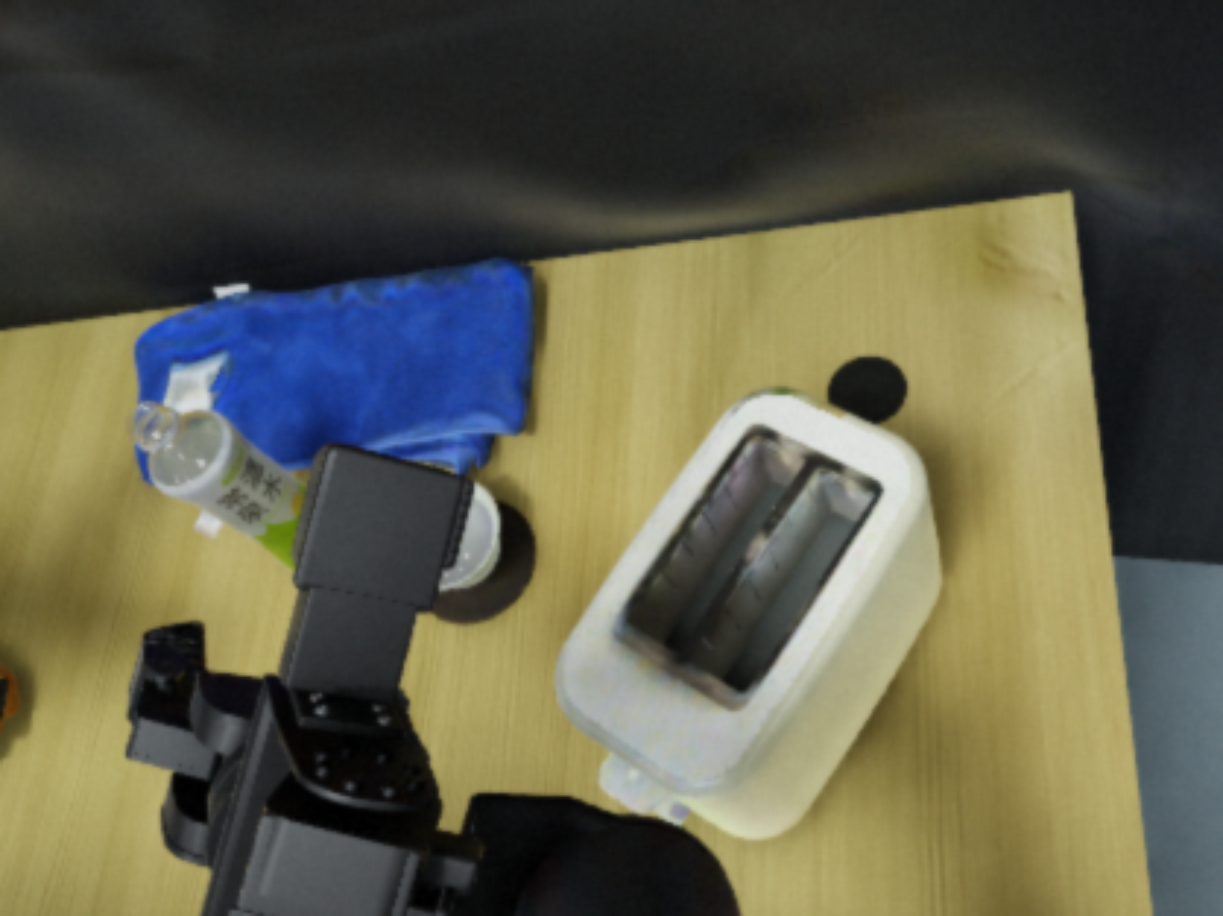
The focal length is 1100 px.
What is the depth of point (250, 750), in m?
0.34
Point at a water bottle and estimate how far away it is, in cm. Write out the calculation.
Pixel: (247, 501)
Opposite edges: (201, 508), (245, 436)
Size in the image = √((245 - 201)² + (508 - 436)²) = 84 px
True size ≈ 5.6 cm
Distance = focal length · true size / size in the image = 1100 · 5.6 / 84 = 73.3 cm
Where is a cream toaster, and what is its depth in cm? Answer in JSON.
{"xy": [779, 671], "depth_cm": 56.3}
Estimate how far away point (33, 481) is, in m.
0.99
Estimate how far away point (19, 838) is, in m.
0.85
